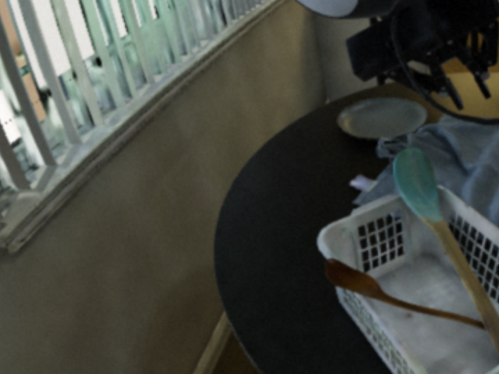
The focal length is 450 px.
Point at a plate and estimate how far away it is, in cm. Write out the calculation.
Pixel: (381, 110)
Opposite edges: (338, 119), (426, 119)
Size in pixels = 426 - 338 = 88 px
Real size ≈ 19.8 cm
Depth = focal length * real size / size in pixels = 450 * 19.8 / 88 = 101.2 cm
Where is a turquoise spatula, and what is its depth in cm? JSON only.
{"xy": [410, 168], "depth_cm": 58.0}
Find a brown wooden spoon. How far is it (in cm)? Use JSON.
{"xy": [369, 288], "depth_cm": 42.3}
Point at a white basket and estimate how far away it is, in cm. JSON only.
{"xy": [407, 339], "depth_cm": 50.8}
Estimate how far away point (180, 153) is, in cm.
121.7
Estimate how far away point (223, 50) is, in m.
1.42
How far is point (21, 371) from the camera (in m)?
0.67
